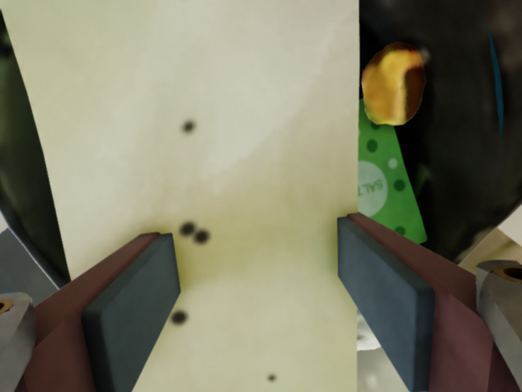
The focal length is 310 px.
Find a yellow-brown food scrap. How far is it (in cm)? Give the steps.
Pixel: (405, 80)
Edge pixels: (389, 44), (399, 124)
Apparent span = sqrt((399 - 389)**2 + (124 - 44)**2) = 81 px
Actual span ~ 4.7 cm
Depth = focal length * actual span / apparent span = 310 * 4.7 / 81 = 18.0 cm
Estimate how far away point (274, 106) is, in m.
0.09
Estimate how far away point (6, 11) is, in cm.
7.1
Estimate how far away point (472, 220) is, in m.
0.18
